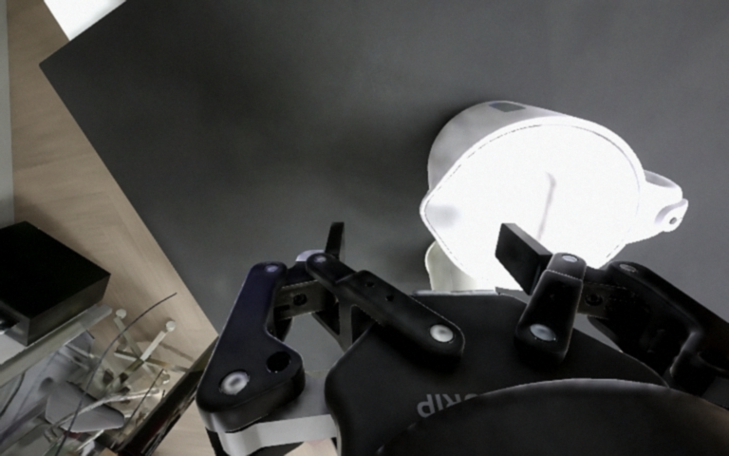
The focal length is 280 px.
<question>Work out how far left or right the point at [160, 14] is from the claw.
[1] left by 0.268 metres [2] right by 0.268 metres</question>
<answer>1</answer>
<question>Would lining up on the point at [310, 49] mean heading right?
[1] No [2] Yes</question>
<answer>1</answer>
<question>Shift the hand to face the point at [571, 118]: how much over and up or down?
[1] right by 0.084 metres, down by 0.062 metres [2] right by 0.084 metres, up by 0.062 metres [3] left by 0.084 metres, up by 0.062 metres [4] left by 0.084 metres, down by 0.062 metres</question>
<answer>2</answer>
<question>How much more forward travel do the fingers need to be level with the point at [160, 14]?
[1] 0.247 metres [2] 0.369 metres [3] 0.165 metres</question>
<answer>1</answer>
<question>Does the TCP fall short of the point at [310, 49] after 0.09 metres along its heading?
[1] No [2] Yes</question>
<answer>2</answer>
<question>To aim at the point at [310, 49], must I shift up or down in what my camera sees?
[1] down [2] up</question>
<answer>2</answer>
